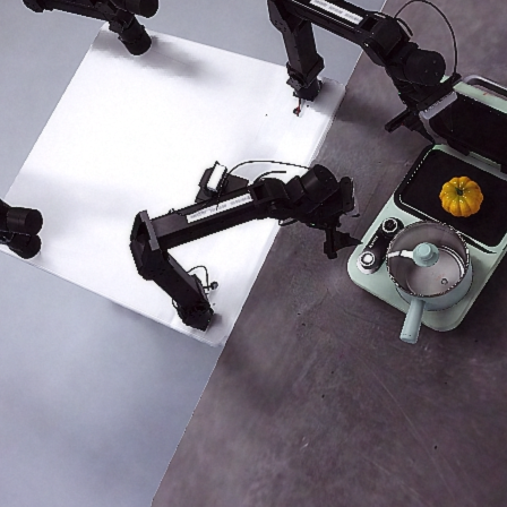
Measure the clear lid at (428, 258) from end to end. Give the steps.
Physical size ≈ 15.6 cm
Endpoints: (385, 258), (468, 258)
Size in the image = 468 − 385 = 83 px
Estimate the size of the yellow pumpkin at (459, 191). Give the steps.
Physical size ≈ 8.4 cm
Endpoints: (453, 177), (469, 215)
Size in the image = √((469 − 453)² + (215 − 177)²) = 41 px
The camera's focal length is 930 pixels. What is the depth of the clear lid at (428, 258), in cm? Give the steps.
Depth = focal length × physical size / size in the image = 930 × 15.6 / 83 = 174.8 cm
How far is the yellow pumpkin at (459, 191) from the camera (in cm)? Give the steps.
Depth = focal length × physical size / size in the image = 930 × 8.4 / 41 = 190.5 cm
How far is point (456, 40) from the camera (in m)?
2.149
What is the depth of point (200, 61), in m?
2.360
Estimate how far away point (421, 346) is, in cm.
187.1
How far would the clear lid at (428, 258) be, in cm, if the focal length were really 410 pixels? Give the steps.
Depth = focal length × physical size / size in the image = 410 × 15.6 / 83 = 77.1 cm
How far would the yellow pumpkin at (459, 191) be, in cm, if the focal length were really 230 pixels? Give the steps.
Depth = focal length × physical size / size in the image = 230 × 8.4 / 41 = 47.1 cm
